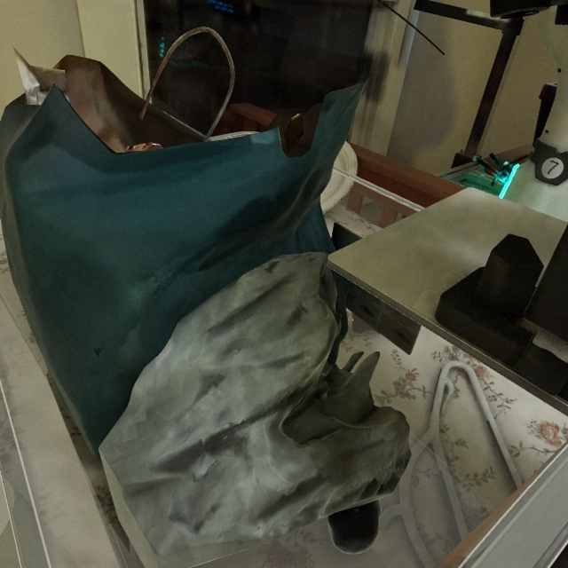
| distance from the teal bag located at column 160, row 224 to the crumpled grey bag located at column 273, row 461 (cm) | 19 |
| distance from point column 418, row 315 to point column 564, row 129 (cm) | 66 |
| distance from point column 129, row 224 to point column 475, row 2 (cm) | 190 |
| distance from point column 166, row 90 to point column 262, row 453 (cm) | 114 |
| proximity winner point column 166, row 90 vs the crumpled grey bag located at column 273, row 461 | crumpled grey bag located at column 273, row 461 |
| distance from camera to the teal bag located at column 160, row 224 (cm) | 30 |
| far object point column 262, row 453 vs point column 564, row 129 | point column 564, row 129 |
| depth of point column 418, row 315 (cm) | 26 |
